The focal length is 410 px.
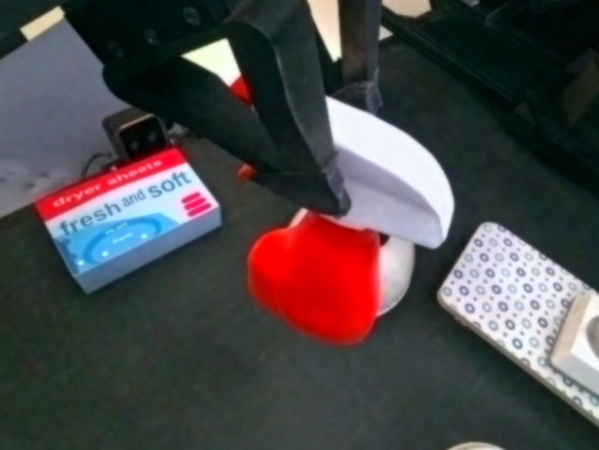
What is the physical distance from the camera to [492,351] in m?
0.36

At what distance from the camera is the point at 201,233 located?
39.4cm

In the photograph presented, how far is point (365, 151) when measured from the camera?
133mm

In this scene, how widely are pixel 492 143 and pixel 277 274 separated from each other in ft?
1.37

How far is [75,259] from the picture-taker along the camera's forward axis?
1.112 ft

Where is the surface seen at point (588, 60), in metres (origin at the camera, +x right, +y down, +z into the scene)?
(0.451, -0.258, 0.585)

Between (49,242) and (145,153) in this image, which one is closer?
(49,242)

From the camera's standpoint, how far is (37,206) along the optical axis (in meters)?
0.36

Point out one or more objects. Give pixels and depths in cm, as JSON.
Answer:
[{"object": "red spray bottle", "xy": [341, 305], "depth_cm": 20.1}, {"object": "white board", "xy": [496, 306], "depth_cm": 34.5}]

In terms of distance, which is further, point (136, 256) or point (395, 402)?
point (136, 256)

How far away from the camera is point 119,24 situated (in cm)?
8.9

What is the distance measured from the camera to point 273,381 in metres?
0.34

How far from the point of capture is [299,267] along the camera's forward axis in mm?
193

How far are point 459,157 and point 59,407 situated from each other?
453mm

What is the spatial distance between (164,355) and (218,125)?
27.1cm

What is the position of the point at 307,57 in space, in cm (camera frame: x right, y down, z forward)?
(0.2, -3.9, 9.3)

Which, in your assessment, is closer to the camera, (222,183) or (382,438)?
(382,438)

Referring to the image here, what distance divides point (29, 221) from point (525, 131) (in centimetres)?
54.9
